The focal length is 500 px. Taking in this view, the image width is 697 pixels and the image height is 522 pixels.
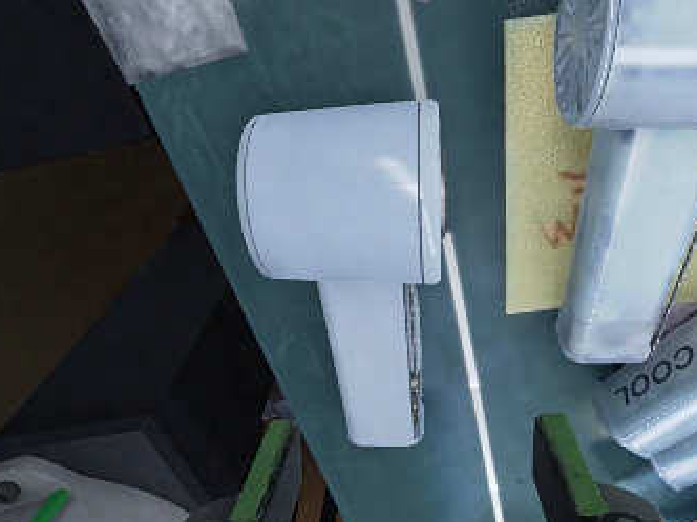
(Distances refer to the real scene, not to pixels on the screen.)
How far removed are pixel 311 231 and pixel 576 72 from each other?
0.090 meters

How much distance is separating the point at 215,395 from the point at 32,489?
171 mm

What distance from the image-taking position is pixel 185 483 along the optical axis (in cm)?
30.6

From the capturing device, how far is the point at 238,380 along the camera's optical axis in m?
0.505

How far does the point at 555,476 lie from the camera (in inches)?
4.44

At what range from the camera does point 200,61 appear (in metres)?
0.183

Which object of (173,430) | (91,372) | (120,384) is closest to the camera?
(173,430)

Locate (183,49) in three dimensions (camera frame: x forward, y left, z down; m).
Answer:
(0.181, 0.054, -0.070)

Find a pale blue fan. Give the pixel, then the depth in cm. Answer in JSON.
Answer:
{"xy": [685, 45], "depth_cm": 11.4}

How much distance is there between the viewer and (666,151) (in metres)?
0.142

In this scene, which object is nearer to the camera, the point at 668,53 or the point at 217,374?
the point at 668,53

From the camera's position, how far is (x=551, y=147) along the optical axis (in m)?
0.183

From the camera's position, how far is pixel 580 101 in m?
0.139

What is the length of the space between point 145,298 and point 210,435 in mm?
183

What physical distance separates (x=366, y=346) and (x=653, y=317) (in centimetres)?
11.3

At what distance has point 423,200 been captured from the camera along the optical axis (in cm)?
13.8

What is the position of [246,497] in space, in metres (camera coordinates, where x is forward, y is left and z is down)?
(0.116, 0.024, 0.056)

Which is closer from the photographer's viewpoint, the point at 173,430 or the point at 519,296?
the point at 519,296
